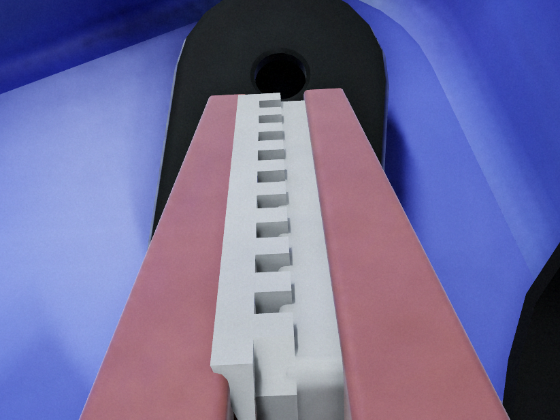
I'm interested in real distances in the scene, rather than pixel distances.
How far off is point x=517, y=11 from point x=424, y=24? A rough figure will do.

~0.02 meters.

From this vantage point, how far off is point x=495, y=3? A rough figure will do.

~0.10 meters.

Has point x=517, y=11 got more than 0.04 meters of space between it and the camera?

Yes.

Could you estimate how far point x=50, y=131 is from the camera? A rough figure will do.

~0.11 meters.

